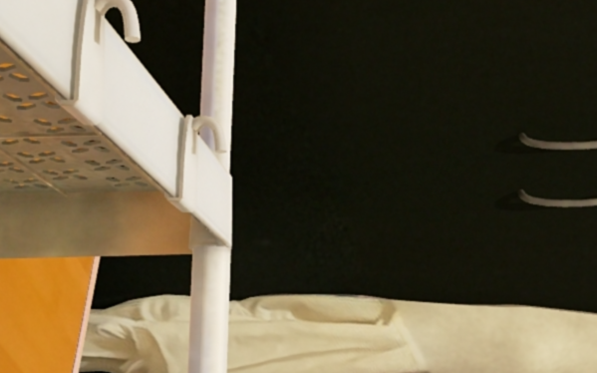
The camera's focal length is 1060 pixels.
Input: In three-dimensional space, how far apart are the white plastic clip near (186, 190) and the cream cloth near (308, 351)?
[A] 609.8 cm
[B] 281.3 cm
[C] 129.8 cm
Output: [C]
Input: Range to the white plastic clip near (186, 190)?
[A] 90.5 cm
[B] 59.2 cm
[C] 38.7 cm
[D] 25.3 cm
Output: [C]
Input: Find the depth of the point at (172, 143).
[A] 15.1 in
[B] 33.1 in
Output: [A]
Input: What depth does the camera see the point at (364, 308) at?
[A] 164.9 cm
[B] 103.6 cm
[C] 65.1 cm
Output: [A]
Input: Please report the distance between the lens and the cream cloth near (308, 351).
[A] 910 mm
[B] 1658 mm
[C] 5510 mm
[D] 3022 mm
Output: [B]
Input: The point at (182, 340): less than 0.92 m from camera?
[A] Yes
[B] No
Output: [B]
